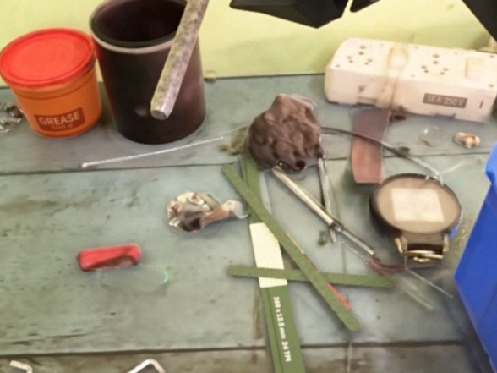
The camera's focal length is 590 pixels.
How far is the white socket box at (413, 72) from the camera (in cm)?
76.4
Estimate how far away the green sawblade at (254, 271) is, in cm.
59.8
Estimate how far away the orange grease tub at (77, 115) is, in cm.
72.0
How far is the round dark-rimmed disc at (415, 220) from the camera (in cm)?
57.7
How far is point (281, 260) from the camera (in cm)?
60.4
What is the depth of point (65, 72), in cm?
69.1
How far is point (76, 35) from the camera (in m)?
0.74
